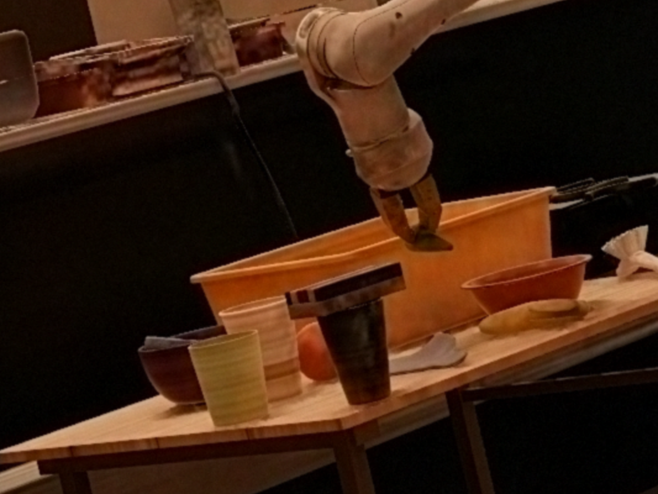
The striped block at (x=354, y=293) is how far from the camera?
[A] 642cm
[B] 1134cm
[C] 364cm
C
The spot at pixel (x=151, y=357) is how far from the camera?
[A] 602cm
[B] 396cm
B
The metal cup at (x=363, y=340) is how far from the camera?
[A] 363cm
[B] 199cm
A
